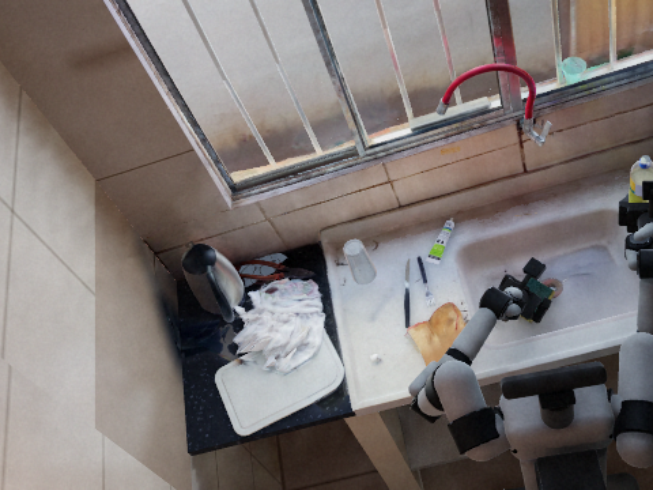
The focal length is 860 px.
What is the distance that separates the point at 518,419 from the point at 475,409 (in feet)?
0.278

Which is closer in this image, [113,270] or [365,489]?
[113,270]

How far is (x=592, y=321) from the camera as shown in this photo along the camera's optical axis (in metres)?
2.116

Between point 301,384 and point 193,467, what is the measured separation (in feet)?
1.146

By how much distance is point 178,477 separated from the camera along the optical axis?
2072 millimetres

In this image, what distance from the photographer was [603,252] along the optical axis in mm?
2309

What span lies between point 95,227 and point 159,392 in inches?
17.23

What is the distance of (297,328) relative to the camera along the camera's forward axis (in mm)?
2261

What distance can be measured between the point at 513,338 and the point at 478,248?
10.23 inches

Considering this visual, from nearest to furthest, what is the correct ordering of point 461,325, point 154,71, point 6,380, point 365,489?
point 6,380 → point 154,71 → point 461,325 → point 365,489

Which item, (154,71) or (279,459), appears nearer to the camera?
(154,71)

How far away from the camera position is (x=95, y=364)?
70.16 inches

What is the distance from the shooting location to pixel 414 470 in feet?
8.704

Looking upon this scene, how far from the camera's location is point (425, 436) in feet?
8.798

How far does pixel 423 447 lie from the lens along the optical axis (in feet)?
8.741

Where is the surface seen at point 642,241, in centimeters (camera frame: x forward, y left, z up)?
(189.0, -68.6, 0.7)

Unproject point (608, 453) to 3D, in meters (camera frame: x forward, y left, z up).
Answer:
(2.797, -0.907, -0.671)
